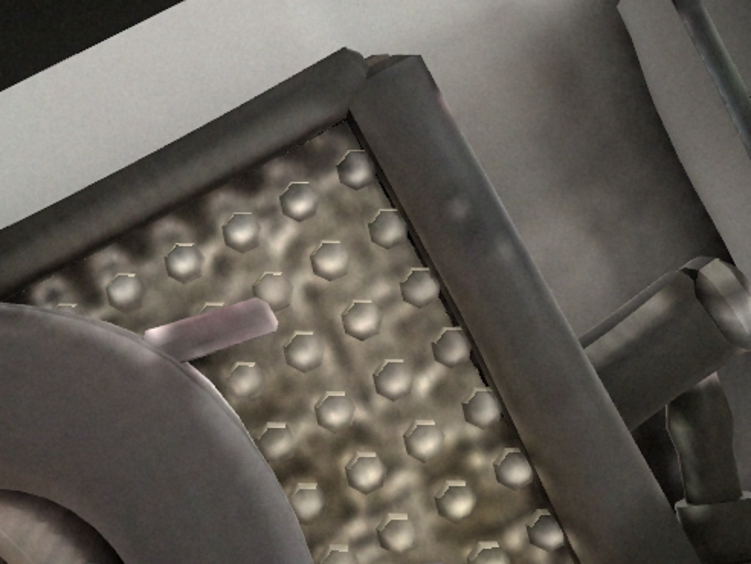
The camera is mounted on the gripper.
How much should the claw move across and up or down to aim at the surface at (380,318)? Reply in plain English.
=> 0.6 inches to the right and 1.0 inches up, then it's aligned.
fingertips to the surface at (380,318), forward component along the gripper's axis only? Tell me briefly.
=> 0.8 inches forward.
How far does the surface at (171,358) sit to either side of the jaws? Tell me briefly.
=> Around 0.4 inches to the left.
